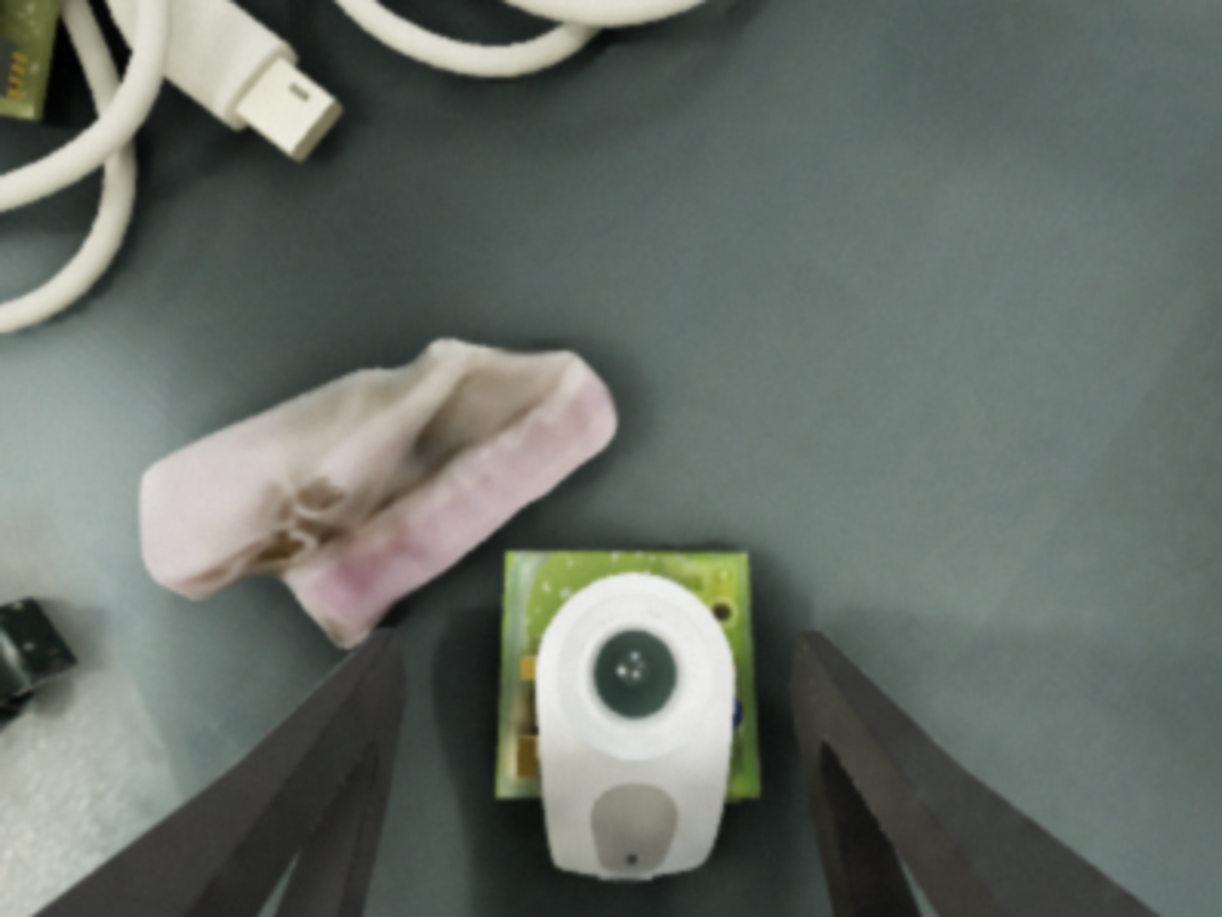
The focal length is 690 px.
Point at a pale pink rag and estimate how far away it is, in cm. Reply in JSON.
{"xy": [494, 441], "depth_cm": 11.0}
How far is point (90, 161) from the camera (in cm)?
10.7
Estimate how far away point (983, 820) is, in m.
0.065
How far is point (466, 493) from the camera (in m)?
0.110
